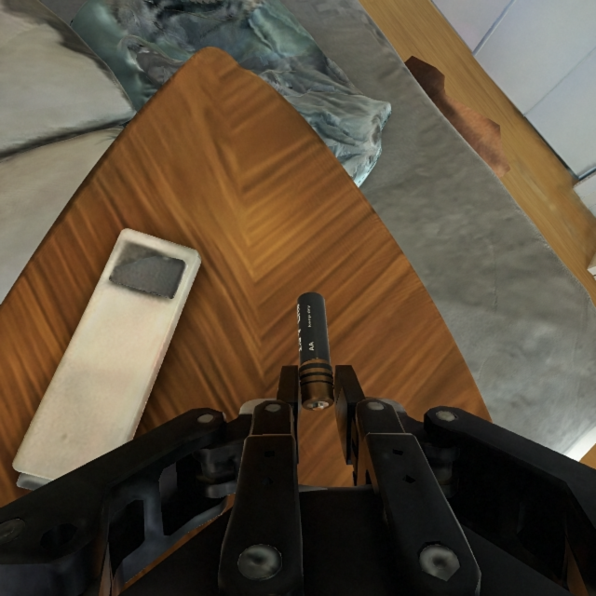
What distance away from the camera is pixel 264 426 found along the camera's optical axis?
0.327 feet

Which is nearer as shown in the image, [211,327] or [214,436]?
[214,436]

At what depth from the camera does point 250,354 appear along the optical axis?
0.227 m

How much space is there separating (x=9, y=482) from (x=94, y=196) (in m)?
0.159

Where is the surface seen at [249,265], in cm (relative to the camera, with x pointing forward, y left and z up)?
(24.2, 3.1, 2.1)

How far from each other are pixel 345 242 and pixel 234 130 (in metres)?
0.111

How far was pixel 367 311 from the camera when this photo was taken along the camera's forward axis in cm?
25.3

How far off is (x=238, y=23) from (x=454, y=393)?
94.8cm

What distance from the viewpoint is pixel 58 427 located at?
18.0cm

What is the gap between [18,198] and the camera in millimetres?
493

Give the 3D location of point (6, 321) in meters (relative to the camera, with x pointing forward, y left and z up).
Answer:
(0.201, 0.154, -0.013)

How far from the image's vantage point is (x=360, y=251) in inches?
10.42

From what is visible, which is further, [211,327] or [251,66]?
[251,66]

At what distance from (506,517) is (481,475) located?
1.2 cm

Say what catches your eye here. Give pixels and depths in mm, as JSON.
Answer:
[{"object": "battery", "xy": [315, 309], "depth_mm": 169}, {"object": "white rectangular block", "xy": [136, 300], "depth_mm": 204}]

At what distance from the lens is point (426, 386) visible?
24.9 centimetres

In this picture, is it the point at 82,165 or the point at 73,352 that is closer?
the point at 73,352

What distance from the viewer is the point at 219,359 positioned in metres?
0.222
